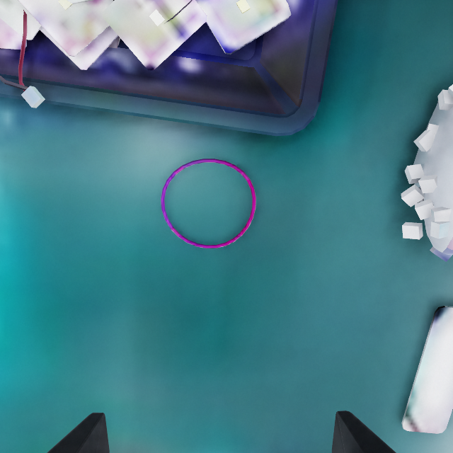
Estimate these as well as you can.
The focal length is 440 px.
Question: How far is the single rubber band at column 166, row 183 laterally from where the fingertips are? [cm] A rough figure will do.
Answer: left 2

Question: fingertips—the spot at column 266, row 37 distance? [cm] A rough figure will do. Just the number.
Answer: 11

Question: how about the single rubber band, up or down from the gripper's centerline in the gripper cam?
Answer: up

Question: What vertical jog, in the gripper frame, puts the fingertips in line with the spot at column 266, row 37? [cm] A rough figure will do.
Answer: up 9

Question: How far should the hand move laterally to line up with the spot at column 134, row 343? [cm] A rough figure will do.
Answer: left 3

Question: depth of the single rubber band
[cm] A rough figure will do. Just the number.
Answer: 16

